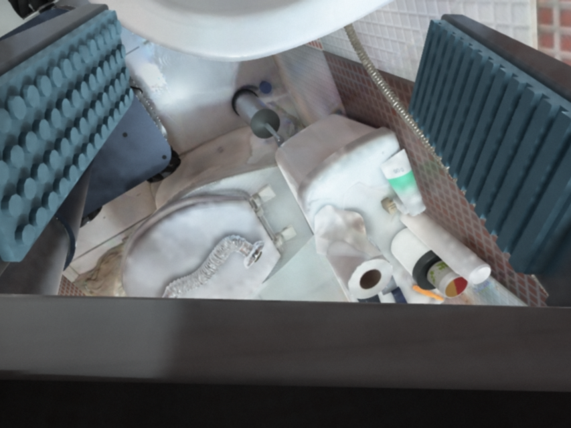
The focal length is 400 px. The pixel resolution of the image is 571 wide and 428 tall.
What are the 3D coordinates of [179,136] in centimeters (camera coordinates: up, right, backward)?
(27.8, -38.0, -142.0)

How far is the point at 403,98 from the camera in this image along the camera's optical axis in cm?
67.0

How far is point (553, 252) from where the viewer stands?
5.6 centimetres

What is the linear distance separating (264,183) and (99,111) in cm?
104.4

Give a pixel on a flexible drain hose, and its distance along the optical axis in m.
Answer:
(244, 245), 1.102 m

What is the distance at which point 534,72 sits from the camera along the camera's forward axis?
0.06 meters

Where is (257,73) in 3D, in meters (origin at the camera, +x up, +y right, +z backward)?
(0.490, -0.100, -1.407)

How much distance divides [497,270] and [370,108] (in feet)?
1.26

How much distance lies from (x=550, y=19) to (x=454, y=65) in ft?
1.18

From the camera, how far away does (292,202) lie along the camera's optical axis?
1.18 metres

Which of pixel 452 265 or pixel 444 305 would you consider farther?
pixel 452 265

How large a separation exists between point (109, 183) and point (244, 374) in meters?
1.24

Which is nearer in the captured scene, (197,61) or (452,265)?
(452,265)

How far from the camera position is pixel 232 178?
108.1cm

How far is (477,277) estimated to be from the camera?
0.69 meters

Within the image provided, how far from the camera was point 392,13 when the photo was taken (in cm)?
56.6

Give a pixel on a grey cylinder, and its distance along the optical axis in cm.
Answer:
[250, 101], 130.3 cm

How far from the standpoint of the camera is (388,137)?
76.3 centimetres

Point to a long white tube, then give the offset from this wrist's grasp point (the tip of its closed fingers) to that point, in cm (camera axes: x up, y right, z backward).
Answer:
(468,269), offset (-13.3, 31.0, -59.1)

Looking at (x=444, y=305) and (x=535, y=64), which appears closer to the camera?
(x=444, y=305)

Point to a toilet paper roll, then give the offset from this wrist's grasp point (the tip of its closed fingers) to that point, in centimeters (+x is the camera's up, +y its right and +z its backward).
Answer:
(347, 251), offset (-11.2, 11.9, -66.7)
